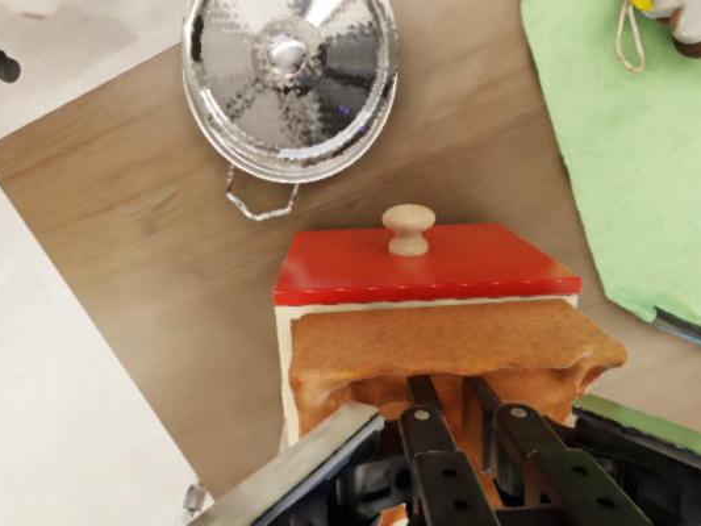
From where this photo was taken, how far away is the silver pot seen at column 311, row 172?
I'd estimate 21.6 cm.
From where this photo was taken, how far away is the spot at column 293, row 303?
I'd estimate 16.2 cm.
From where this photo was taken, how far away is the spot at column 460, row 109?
I'd estimate 23.4 cm.
